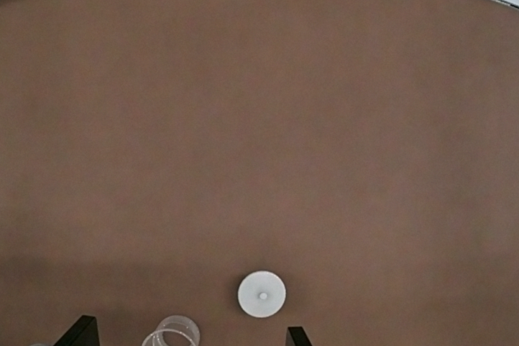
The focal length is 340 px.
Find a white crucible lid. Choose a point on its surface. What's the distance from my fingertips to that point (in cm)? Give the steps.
Where the fingertips would meet: at (192, 333), depth ≈ 15.5 cm
White crucible lid: at (261, 296), depth ≈ 33.6 cm
Forward = object depth - fingertip depth = 33.6 - 15.5 = 18.1 cm
Right of the fingertips ≈ 6.2 cm
Down from the fingertips ≈ 4.6 cm
Total distance = √(forward² + right² + down²) = √(18.1² + 6.2² + 4.6²) = 19.7 cm
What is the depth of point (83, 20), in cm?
44.9
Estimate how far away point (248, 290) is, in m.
0.344
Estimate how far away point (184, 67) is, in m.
0.429
